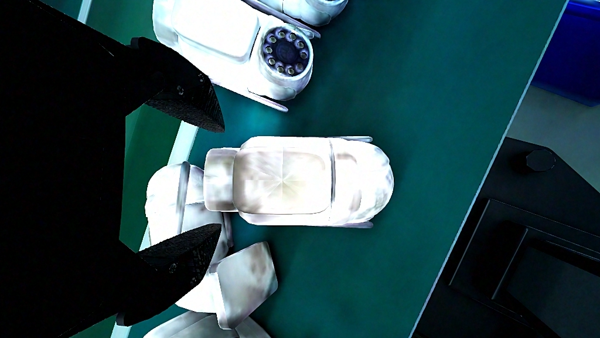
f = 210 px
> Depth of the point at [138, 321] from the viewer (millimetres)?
Approx. 91 mm
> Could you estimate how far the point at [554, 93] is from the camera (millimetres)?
Approx. 719 mm
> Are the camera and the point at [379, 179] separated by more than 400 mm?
Nope
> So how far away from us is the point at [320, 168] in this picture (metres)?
Approx. 0.158 m
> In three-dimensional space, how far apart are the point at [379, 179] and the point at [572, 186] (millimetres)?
Approx. 658 mm
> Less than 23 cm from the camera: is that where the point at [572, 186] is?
Nope
